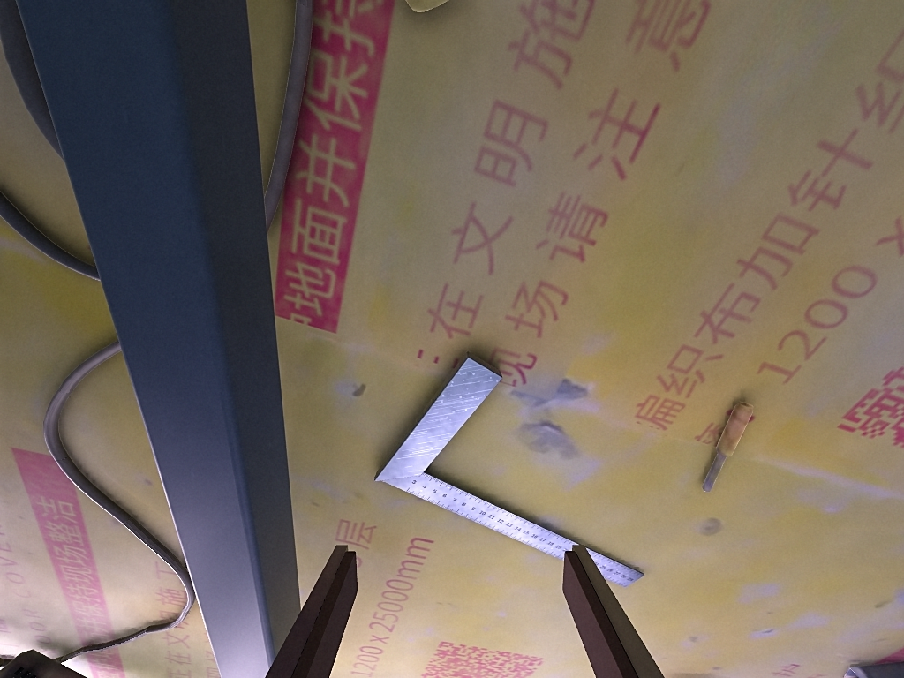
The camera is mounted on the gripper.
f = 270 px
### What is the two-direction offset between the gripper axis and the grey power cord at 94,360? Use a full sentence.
In the plane normal to the approach direction, the tool must move to align with the grey power cord at 94,360 by 24 centimetres to the left and 5 centimetres up.

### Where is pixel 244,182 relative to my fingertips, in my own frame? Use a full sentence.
The move that takes the tool tip to pixel 244,182, in its own frame, is 7 centimetres to the left, 12 centimetres up and 1 centimetre forward.

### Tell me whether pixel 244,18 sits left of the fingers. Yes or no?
yes

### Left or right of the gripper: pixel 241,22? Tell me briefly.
Relative to my fingers, pixel 241,22 is on my left.

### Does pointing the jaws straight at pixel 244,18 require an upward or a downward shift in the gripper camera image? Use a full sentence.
Aiming the end effector at pixel 244,18 requires, in the camera image, a move up.

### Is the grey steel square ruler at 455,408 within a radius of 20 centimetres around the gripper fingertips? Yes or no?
yes

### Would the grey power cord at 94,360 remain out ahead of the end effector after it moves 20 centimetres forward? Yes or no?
no

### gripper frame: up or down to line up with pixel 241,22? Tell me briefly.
Move the gripper up.

